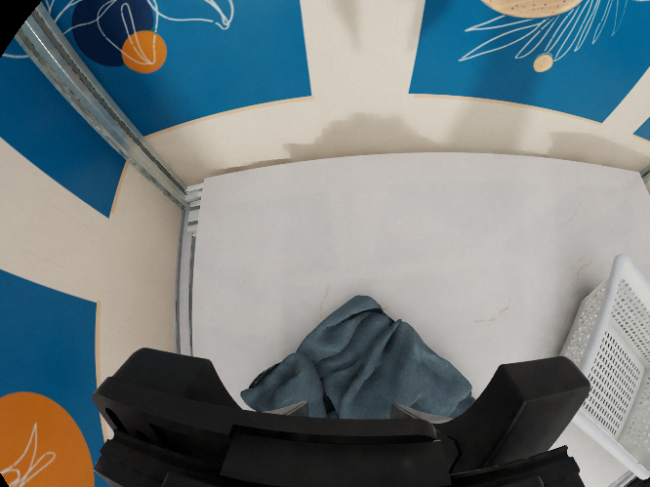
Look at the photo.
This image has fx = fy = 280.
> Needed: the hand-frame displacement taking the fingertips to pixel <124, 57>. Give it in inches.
10.4 left, then 11.3 up, then 5.9 forward
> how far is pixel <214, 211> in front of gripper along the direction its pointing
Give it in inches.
12.1
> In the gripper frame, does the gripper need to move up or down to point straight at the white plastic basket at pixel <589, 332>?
down
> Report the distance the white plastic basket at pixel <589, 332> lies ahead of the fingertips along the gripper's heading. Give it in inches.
5.0
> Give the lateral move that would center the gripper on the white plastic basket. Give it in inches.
13.1 right
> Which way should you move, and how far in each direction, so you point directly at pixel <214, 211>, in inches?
8.8 left, then 2.4 up
